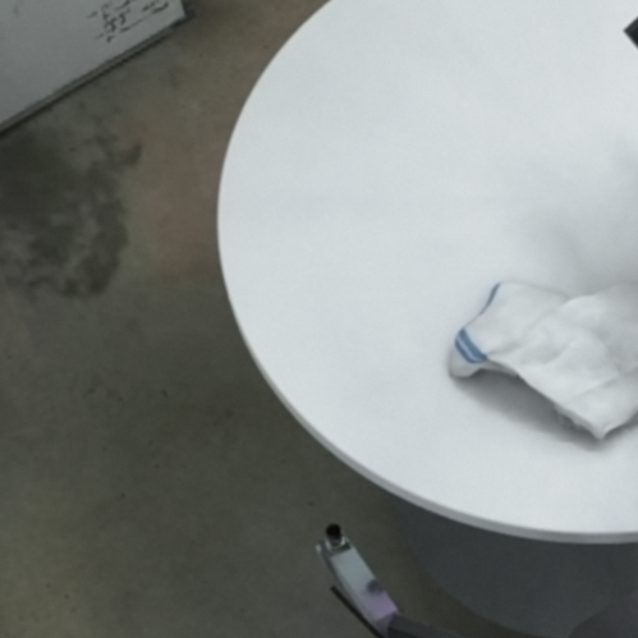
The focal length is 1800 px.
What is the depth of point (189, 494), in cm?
278.0
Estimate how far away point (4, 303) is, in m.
2.945
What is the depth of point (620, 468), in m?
2.000
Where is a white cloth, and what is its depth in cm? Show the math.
Pixel: (614, 356)
Opposite edges: (581, 296), (584, 429)
Size in the image = sqrt((584 - 581)^2 + (429 - 296)^2) = 133 px
Actual size ≈ 15.2 cm
Distance = focal length * actual size / size in the image = 1800 * 15.2 / 133 = 205.7 cm
